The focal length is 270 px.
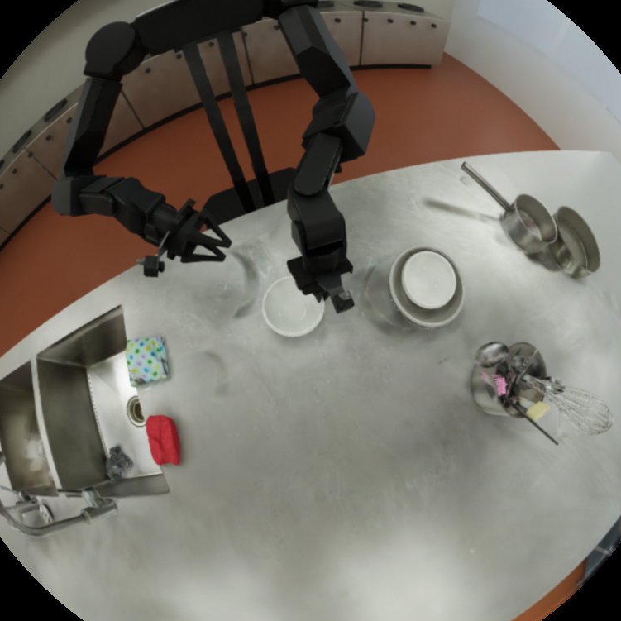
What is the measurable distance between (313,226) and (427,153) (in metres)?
1.968

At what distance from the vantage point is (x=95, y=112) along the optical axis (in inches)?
12.69

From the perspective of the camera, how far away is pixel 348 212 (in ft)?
2.093

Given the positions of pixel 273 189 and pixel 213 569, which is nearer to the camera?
pixel 213 569

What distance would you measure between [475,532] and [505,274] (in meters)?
0.674

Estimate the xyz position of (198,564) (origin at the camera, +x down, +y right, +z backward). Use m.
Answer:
(0.638, -0.284, -0.410)

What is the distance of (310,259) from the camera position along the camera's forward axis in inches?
15.69

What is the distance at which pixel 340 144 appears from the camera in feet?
1.324

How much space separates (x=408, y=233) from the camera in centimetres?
61.5

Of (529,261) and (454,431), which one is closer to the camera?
(454,431)

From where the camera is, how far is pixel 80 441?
64.4cm

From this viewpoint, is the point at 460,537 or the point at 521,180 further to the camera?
the point at 521,180

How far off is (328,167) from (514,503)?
873mm

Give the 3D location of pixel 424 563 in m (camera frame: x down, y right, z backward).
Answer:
(0.607, 0.271, -0.391)

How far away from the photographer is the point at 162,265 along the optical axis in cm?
36.1

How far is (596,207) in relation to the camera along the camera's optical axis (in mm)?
640

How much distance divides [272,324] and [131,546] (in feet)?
2.528
